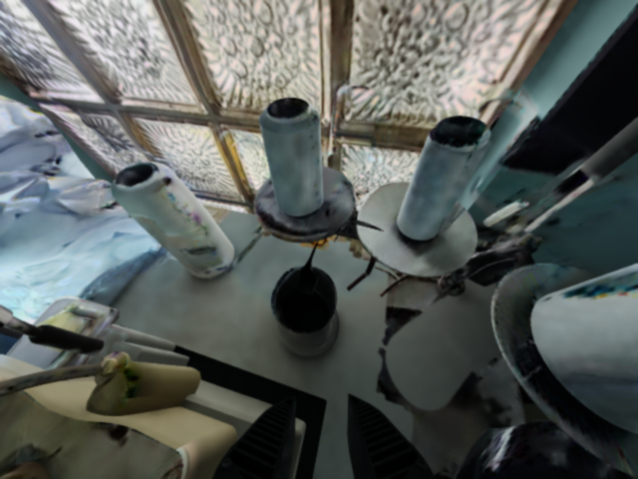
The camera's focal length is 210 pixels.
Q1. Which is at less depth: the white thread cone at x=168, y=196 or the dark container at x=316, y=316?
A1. white thread cone

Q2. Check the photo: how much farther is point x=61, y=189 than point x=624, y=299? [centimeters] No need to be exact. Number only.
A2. 17

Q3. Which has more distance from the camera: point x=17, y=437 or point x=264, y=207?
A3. point x=264, y=207

